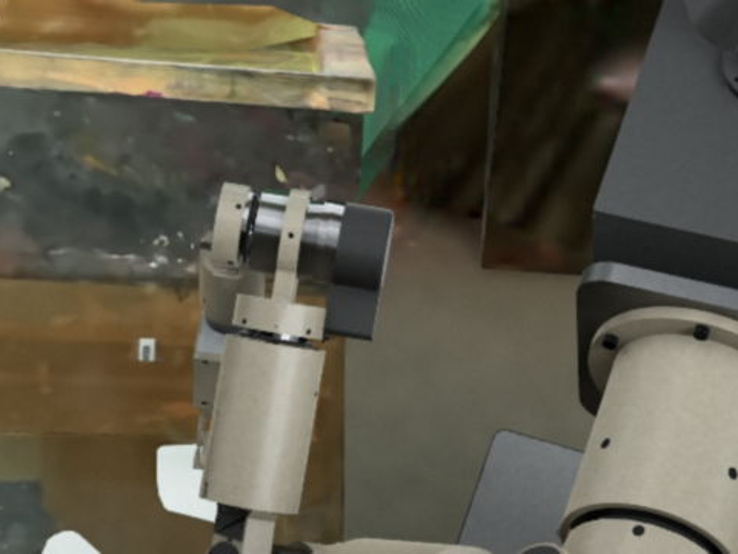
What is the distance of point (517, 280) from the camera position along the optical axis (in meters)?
3.86

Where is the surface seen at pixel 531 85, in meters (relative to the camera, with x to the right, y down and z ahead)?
(0.158, -0.186, 3.581)

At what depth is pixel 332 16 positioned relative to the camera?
156.20 inches

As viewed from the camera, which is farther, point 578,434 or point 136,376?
point 578,434

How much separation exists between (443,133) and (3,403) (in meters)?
1.24

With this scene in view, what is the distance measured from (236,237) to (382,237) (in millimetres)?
99

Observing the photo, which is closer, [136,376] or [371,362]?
[136,376]

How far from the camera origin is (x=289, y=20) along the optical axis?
2.94 metres

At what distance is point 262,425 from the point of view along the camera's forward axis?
8.158ft

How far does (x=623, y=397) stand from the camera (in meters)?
2.38

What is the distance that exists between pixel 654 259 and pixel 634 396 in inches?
3.88

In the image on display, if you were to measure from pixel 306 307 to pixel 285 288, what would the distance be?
0.02 m

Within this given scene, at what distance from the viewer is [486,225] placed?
3.80m

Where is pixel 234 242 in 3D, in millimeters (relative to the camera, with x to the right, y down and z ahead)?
(-91, -23, 2496)

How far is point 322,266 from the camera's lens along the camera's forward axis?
8.192ft

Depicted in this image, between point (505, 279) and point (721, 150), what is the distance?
4.793 feet

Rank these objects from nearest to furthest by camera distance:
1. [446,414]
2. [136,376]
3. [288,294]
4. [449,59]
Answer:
1. [288,294]
2. [136,376]
3. [449,59]
4. [446,414]

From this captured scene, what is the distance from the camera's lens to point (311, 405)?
2.51 meters

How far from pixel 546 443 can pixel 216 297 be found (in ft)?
2.97

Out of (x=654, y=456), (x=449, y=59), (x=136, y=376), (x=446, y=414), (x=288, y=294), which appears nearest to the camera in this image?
(x=654, y=456)

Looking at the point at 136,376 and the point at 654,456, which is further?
the point at 136,376

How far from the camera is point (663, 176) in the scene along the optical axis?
2.40 m

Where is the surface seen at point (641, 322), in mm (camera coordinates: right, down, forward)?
(177, 29, 2388)
